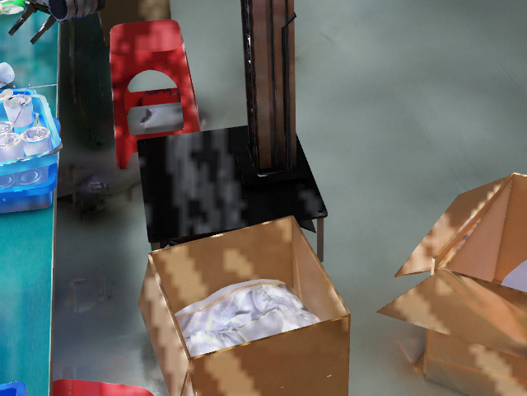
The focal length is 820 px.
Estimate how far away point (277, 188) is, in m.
2.370
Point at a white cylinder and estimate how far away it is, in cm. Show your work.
Location: (31, 138)
Opposite edges: (20, 137), (49, 130)
Size in pixels = sqrt((49 - 20)**2 + (137 - 130)**2) = 30 px
Physical size ~ 5.9 cm
Depth = focal length * physical size / size in pixels = 820 * 5.9 / 30 = 161.3 cm
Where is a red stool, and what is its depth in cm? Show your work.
Location: (140, 53)
Opposite edges: (112, 96), (194, 90)
Size in pixels = sqrt((194 - 112)**2 + (96 - 90)**2) = 82 px
Physical size ~ 28.9 cm
Depth = focal length * physical size / size in pixels = 820 * 28.9 / 82 = 289.0 cm
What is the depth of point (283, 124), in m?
2.313
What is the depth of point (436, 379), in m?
2.200
